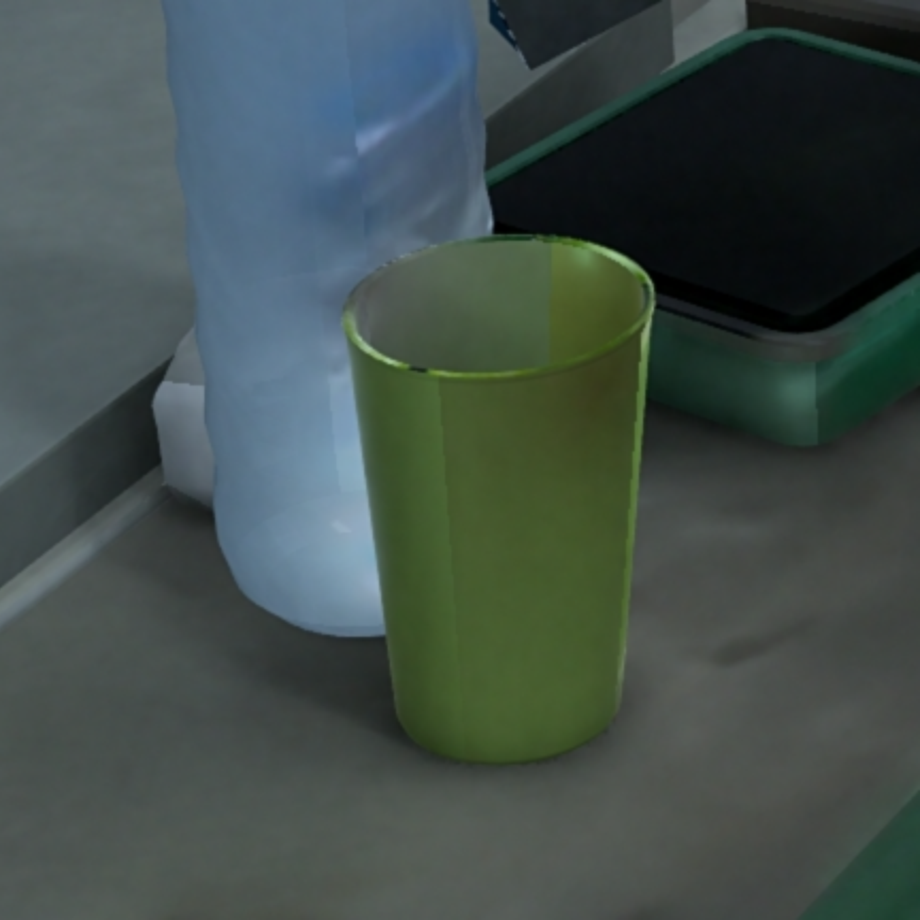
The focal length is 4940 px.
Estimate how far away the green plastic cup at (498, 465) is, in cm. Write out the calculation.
Actual size ≈ 13.3 cm
Endpoints: (498, 234), (498, 764)
Apparent size = 764 − 234 = 530 px
Depth = focal length × actual size ÷ apparent size = 4940 × 13.3 ÷ 530 = 124.0 cm
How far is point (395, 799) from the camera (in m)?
1.236
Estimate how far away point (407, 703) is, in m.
1.251
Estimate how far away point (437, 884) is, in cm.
120.0
